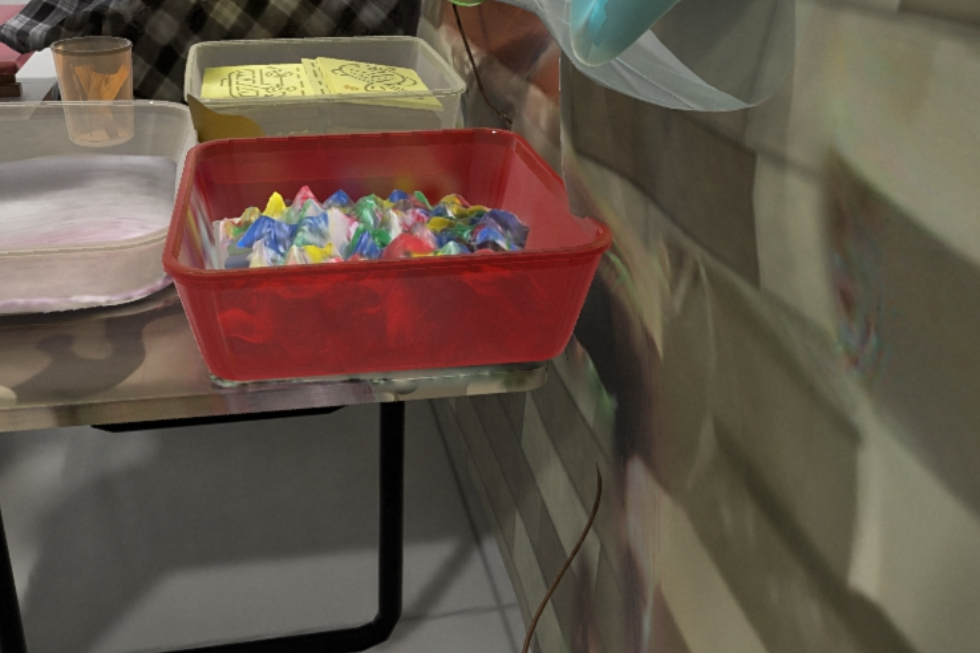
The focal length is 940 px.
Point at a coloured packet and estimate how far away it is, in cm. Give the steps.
Position in the image: (466, 227)
Opposite edges: (399, 222), (502, 226)
Size in pixels = √((502 - 399)² + (226 - 222)²) = 103 px
Real size ≈ 5.8 cm
Distance from the camera = focal length · real size / size in pixels = 940 · 5.8 / 103 = 52.9 cm
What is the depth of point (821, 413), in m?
0.28
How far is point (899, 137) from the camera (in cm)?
23.6
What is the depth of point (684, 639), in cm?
36.4
